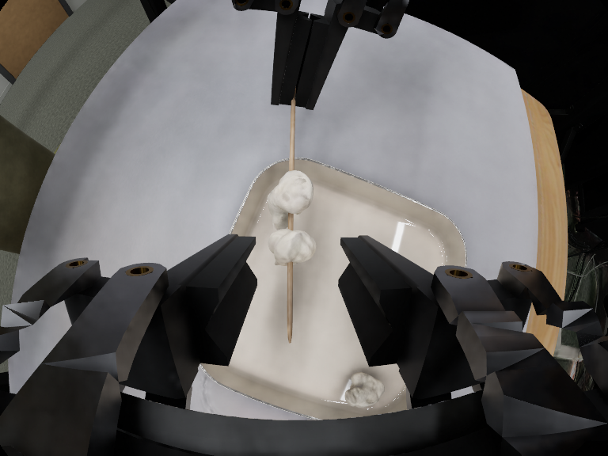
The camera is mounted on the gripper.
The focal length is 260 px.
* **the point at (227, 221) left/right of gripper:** Left.
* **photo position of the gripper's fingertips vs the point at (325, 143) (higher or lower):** Lower.
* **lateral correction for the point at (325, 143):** Right.
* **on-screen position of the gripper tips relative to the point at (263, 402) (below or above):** Above.
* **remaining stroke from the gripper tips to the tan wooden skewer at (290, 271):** 0.8 cm.
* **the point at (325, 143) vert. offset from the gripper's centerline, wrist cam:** Up by 6.2 cm.
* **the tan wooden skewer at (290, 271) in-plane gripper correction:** Left by 0.3 cm, down by 0.7 cm.
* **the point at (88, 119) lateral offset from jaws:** Left by 22.3 cm.
